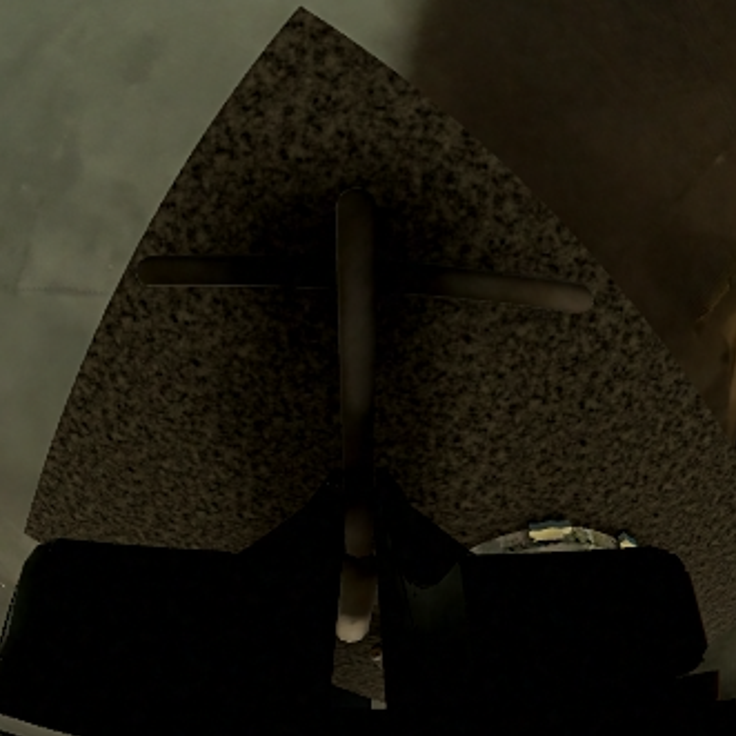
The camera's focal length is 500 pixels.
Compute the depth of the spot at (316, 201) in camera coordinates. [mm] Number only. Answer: 138
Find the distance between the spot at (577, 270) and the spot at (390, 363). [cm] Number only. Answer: 6.7
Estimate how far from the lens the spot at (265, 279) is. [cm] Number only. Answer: 11.6
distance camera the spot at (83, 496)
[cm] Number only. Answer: 20.0
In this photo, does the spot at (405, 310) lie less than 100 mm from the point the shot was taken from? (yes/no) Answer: no
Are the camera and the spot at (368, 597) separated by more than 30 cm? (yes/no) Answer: no
